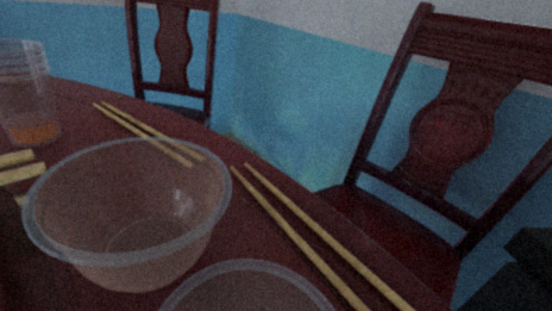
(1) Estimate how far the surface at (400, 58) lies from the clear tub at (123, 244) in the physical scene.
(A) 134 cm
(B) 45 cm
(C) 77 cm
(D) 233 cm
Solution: (C) 77 cm
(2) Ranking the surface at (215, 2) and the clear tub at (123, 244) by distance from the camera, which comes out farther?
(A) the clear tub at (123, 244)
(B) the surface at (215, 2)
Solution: (B) the surface at (215, 2)
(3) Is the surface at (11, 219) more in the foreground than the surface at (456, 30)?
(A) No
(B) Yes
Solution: (B) Yes
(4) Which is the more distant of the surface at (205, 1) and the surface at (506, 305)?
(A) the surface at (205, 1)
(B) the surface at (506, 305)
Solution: (A) the surface at (205, 1)
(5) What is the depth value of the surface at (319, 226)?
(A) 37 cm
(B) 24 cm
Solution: (B) 24 cm
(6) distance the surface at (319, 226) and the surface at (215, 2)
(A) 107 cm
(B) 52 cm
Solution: (A) 107 cm
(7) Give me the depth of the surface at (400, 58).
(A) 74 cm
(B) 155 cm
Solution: (A) 74 cm
